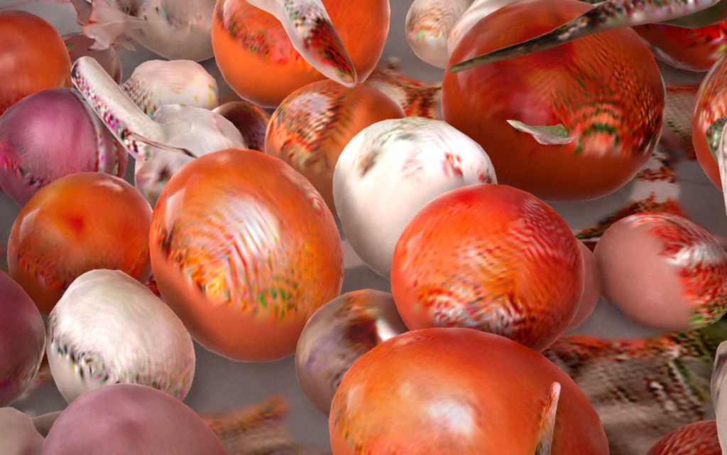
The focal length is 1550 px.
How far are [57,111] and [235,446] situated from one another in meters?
0.108

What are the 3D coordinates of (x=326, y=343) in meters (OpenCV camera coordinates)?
(-0.008, 0.025, 0.335)

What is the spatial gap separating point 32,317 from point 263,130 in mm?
103

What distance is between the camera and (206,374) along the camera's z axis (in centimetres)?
36.6

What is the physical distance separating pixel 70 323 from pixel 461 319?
8.5cm

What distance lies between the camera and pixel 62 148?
39.8cm

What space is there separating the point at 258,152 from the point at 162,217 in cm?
2.7

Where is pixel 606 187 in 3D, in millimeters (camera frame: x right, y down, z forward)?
(62, -10, 393)

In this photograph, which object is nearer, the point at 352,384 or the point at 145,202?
the point at 352,384

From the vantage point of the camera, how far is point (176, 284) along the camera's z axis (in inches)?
13.70

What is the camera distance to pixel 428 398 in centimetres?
29.1

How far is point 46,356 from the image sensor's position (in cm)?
37.1

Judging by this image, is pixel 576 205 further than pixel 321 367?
Yes

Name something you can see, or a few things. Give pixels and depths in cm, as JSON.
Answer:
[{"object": "round pink vegetable", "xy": [678, 267], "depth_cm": 35.3}]

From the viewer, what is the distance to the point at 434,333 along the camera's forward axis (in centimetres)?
30.7

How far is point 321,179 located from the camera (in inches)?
15.54

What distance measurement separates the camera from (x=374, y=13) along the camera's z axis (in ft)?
1.431

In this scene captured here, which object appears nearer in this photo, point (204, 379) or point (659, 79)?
point (204, 379)
